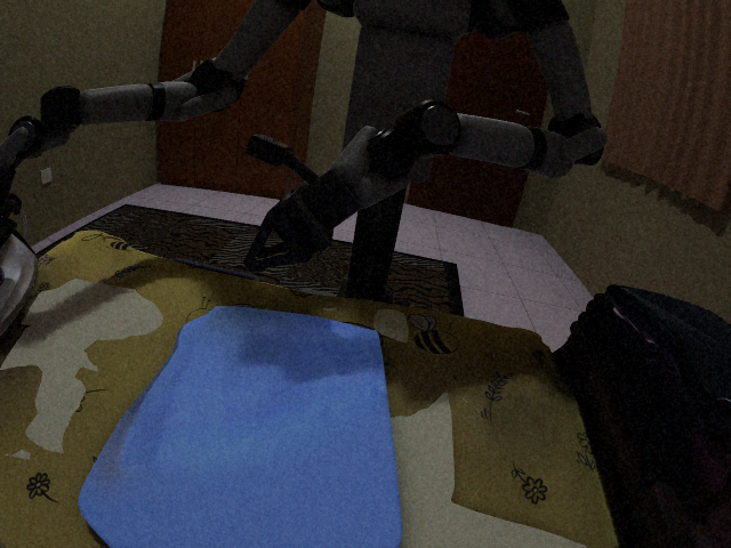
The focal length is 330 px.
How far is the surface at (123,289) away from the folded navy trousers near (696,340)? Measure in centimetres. approximately 81.0 centimeters
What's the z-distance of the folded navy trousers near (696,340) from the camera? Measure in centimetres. approximately 25.9 centimeters
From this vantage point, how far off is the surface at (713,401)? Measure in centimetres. approximately 17.4 centimeters
